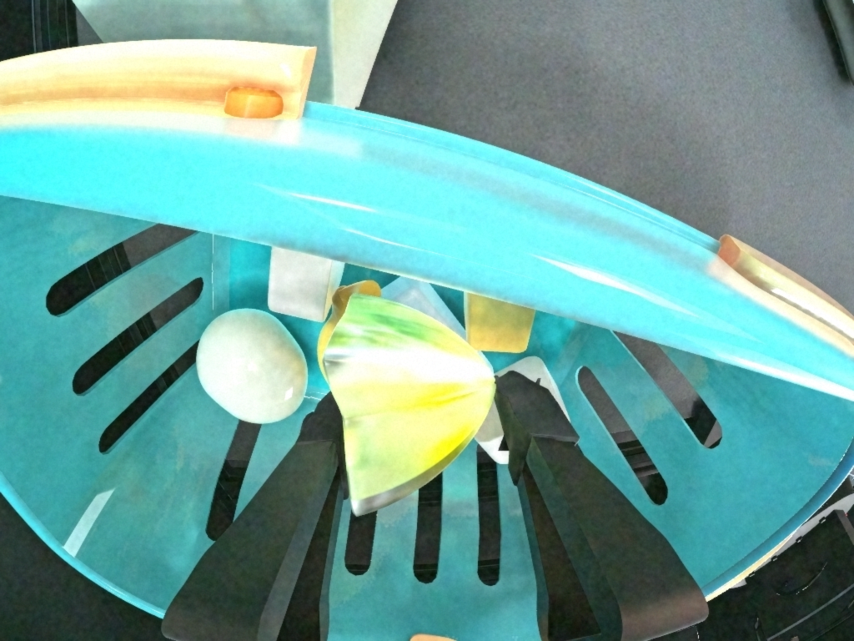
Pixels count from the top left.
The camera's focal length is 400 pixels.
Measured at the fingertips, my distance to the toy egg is 0.076 m.
